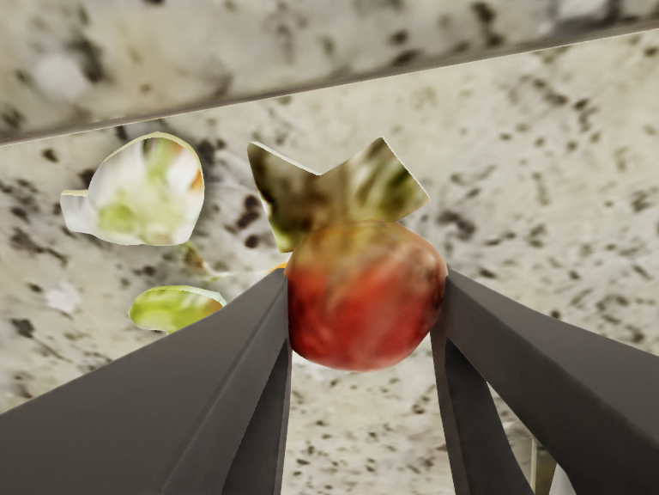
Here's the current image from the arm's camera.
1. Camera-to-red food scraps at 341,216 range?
~94 mm
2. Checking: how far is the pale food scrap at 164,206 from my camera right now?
~147 mm
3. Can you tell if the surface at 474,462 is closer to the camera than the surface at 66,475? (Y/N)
N
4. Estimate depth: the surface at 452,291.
~92 mm
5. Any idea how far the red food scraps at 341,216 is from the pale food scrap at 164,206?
~70 mm
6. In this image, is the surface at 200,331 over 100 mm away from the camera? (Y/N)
N
